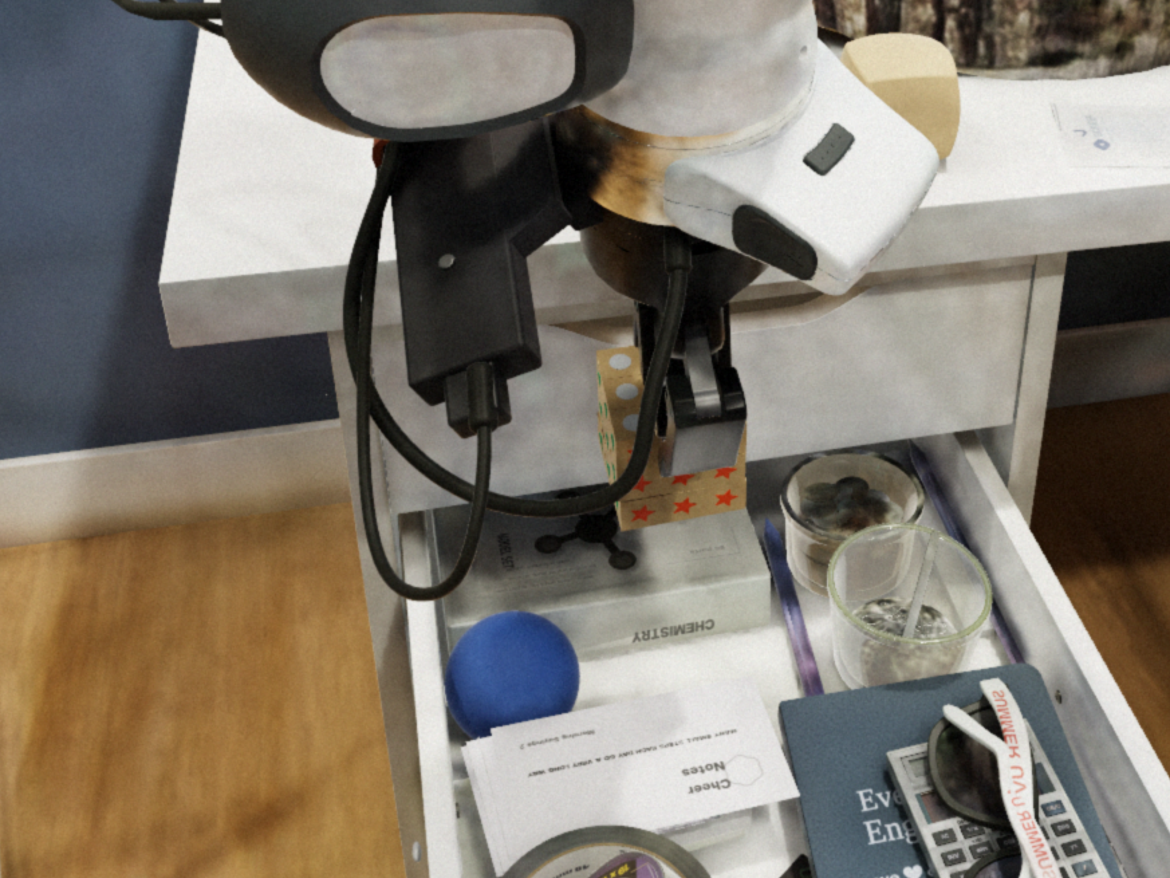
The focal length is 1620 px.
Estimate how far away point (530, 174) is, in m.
0.544
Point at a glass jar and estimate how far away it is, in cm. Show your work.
Position in the image: (874, 567)
Edges: (831, 609), (991, 594)
Apparent size = sqrt((991 - 831)^2 + (609 - 594)^2) = 161 px
Physical size ≈ 8.0 cm
Depth = focal length * physical size / apparent size = 1620 * 8.0 / 161 = 80.5 cm
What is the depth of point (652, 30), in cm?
46.5
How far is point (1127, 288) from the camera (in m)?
1.816
